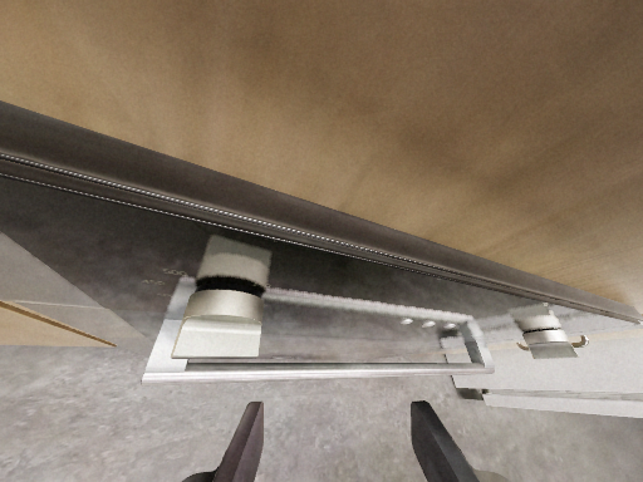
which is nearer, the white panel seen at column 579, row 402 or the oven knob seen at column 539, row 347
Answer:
I'd say the oven knob.
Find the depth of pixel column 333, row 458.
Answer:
Roughly 25.0 in.
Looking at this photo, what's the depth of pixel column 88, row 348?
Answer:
20.6 in from the camera.
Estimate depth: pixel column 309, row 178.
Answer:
It's 3.2 in away.
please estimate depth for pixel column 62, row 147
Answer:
Roughly 2.2 in.
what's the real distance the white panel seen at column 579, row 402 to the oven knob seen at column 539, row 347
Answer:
My estimate is 31.2 in.
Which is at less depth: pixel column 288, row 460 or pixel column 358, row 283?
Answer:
Pixel column 358, row 283.
